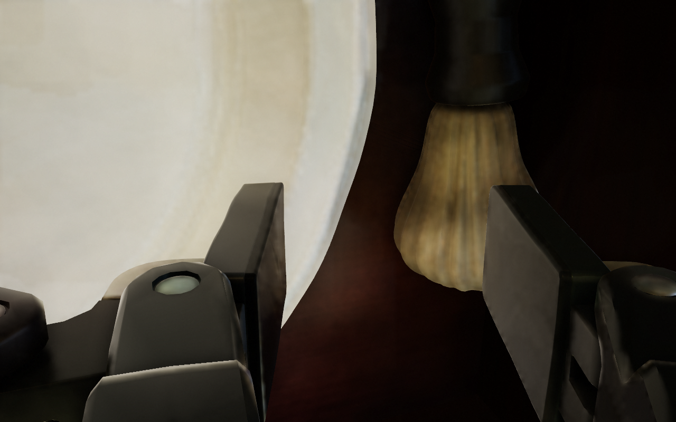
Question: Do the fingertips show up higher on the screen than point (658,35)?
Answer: no

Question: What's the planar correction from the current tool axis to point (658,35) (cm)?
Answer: right: 7.9 cm, then up: 2.7 cm

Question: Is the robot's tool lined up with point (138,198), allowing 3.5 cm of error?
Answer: no

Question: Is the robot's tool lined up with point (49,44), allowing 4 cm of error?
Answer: no

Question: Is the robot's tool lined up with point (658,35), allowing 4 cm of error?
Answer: no

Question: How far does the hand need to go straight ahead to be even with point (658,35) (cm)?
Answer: 7.7 cm

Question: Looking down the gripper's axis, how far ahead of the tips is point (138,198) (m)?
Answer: 0.056 m

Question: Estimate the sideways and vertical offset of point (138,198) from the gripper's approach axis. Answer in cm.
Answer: left: 6.1 cm, then down: 1.3 cm

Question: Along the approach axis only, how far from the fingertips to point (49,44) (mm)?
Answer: 51 mm

